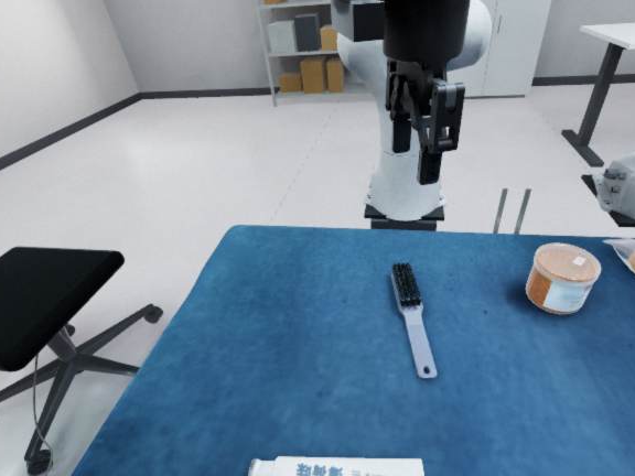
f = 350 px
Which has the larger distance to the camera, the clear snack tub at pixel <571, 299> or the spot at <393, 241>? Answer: The spot at <393, 241>.
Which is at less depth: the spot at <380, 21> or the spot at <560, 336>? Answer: The spot at <380, 21>.
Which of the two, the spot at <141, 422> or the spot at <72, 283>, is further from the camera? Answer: The spot at <72, 283>.
